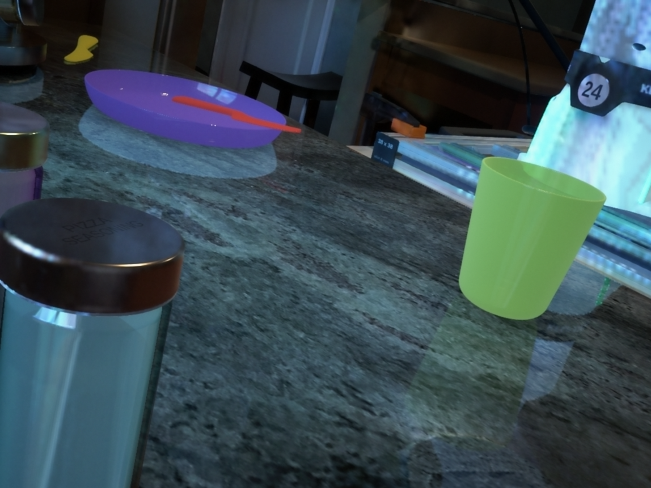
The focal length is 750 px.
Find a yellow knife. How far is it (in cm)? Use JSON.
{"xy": [80, 55], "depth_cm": 85.1}
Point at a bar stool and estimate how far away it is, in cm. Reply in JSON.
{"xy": [294, 87], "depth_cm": 268.3}
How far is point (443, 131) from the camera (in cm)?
110.8
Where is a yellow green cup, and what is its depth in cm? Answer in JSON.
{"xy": [511, 243], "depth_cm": 42.8}
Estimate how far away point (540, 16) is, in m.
1.287
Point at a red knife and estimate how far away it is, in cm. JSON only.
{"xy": [214, 108], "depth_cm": 71.7}
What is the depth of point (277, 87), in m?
2.635
